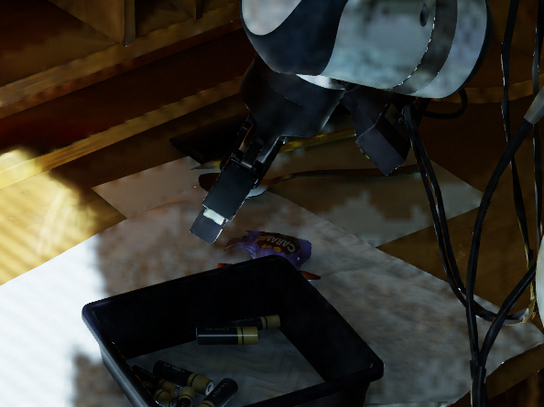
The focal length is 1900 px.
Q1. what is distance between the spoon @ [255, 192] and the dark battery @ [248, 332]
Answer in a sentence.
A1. The actual distance between the spoon @ [255, 192] and the dark battery @ [248, 332] is close to 0.8 feet.

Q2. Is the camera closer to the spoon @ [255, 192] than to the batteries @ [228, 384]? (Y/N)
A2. N

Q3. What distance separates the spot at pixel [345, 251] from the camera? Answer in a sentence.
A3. The distance between the lens and the spot at pixel [345, 251] is 5.2 feet.

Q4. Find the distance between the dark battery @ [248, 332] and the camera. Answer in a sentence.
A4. Relative to the camera, the dark battery @ [248, 332] sits at a depth of 4.8 feet.

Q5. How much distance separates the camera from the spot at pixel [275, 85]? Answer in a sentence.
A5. From the viewpoint of this photo, the spot at pixel [275, 85] is 4.7 feet away.

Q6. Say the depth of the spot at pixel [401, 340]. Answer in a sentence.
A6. Looking through the camera, the spot at pixel [401, 340] is about 4.8 feet away.

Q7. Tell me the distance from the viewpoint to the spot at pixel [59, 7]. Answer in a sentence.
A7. Relative to the camera, the spot at pixel [59, 7] sits at a depth of 5.3 feet.

